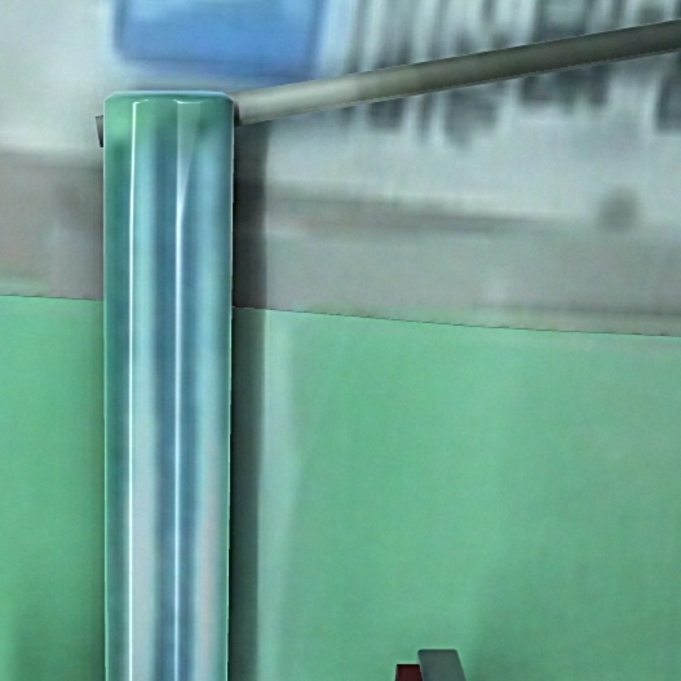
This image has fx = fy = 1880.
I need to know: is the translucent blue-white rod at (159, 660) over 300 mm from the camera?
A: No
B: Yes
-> A: No
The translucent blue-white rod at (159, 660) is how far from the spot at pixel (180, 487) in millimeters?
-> 18 mm
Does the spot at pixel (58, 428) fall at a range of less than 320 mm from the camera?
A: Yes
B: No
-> A: Yes
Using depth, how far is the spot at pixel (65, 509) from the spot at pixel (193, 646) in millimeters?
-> 20 mm
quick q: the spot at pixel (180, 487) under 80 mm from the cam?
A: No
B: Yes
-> A: No
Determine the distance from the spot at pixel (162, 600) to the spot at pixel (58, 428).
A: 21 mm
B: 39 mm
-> A: 21 mm
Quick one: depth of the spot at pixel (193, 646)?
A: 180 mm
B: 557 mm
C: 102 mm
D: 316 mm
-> A: 180 mm
